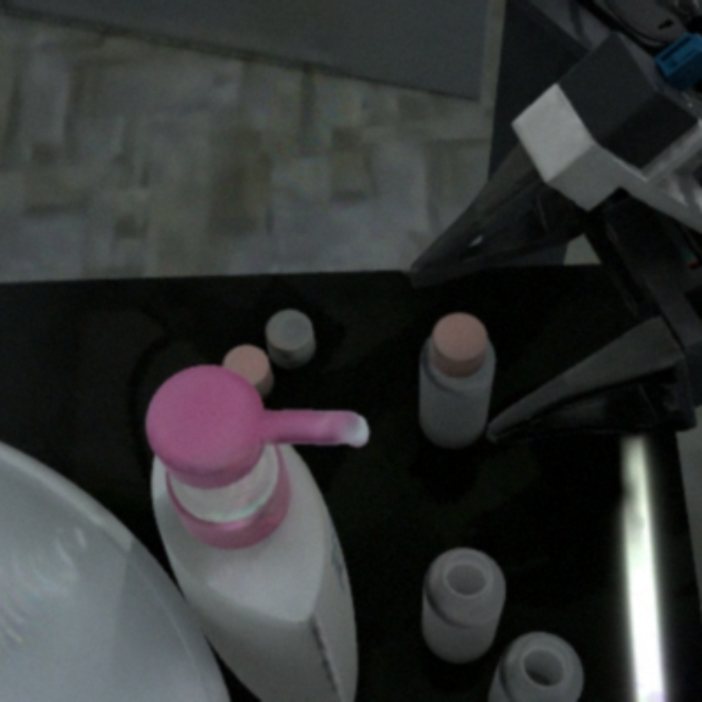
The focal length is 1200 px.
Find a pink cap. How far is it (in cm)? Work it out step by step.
Pixel: (451, 358)
Edges: (455, 377), (462, 314)
Apparent span = √((462 - 455)² + (377 - 314)²) = 63 px
Real span ≈ 2.7 cm
Depth = focal length × real span / apparent span = 1200 × 2.7 / 63 = 51.4 cm
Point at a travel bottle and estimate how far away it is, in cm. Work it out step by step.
Pixel: (451, 613)
Edges: (423, 603), (501, 607)
Apparent span = √((501 - 423)² + (607 - 603)²) = 78 px
Real span ≈ 3.1 cm
Depth = focal length × real span / apparent span = 1200 × 3.1 / 78 = 47.7 cm
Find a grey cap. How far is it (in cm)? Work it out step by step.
Pixel: (286, 341)
Edges: (284, 310), (296, 368)
Apparent span = √((296 - 284)² + (368 - 310)²) = 59 px
Real span ≈ 3.0 cm
Depth = focal length × real span / apparent span = 1200 × 3.0 / 59 = 61.0 cm
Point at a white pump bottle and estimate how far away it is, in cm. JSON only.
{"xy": [250, 555], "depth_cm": 36.7}
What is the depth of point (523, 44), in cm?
77.2
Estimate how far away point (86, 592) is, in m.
0.451
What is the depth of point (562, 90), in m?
0.386
